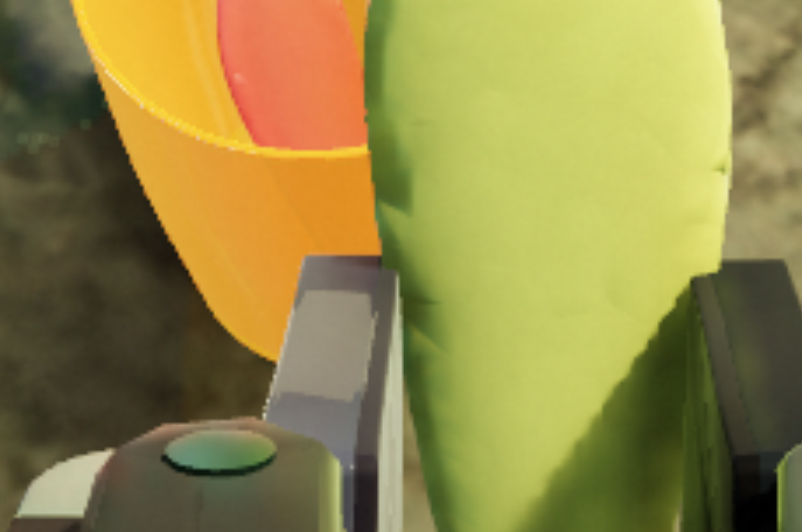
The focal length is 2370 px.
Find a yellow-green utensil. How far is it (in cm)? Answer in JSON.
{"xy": [558, 232], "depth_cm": 15.4}
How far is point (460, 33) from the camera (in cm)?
14.6
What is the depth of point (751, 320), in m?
0.147
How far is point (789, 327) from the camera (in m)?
0.146
